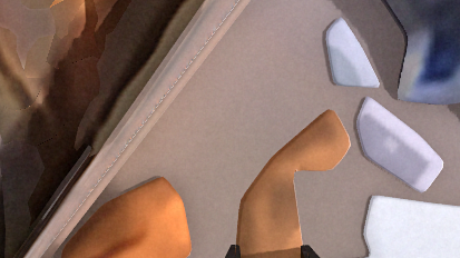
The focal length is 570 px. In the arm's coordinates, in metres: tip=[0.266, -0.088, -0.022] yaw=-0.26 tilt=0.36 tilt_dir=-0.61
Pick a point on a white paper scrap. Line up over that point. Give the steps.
White paper scrap: at (355, 60)
Going straight down, the gripper lands at: (192, 129)
Offset right in the picture ≈ 0.060 m
Offset up in the picture ≈ 0.030 m
Picture right, in the arm's axes = (cos(yaw), sin(yaw)) = (cos(-0.26), sin(-0.26)) = (0.966, -0.257)
Picture up, in the arm's axes = (-sin(yaw), cos(yaw)) = (0.257, 0.966)
Move = offset right × picture right + offset up × picture up = 0.060 × (0.966, -0.257) + 0.030 × (0.257, 0.966) = (0.066, 0.014) m
Target = tip + move = (0.266, -0.088) + (0.066, 0.014) = (0.332, -0.074) m
Distance to move = √(0.066² + 0.014²) = 0.067 m
Lined up before moving (within 0.02 m)? 0.067 ≥ 0.02, so no
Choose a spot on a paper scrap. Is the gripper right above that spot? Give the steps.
Paper scrap: at (418, 160)
Going straight down, the gripper lands at: (192, 129)
Offset right in the picture ≈ 0.082 m
Offset up in the picture ≈ -0.010 m
Picture right, in the arm's axes = (cos(yaw), sin(yaw)) = (cos(-0.26), sin(-0.26)) = (0.966, -0.257)
Picture up, in the arm's axes = (-sin(yaw), cos(yaw)) = (0.257, 0.966)
Move = offset right × picture right + offset up × picture up = 0.082 × (0.966, -0.257) + (-0.010) × (0.257, 0.966) = (0.077, -0.031) m
Target = tip + move = (0.266, -0.088) + (0.077, -0.031) = (0.343, -0.119) m
Distance to move = √(0.077² + (-0.031)²) = 0.083 m
Lined up (within 0.02 m)? 0.083 ≥ 0.02, so no
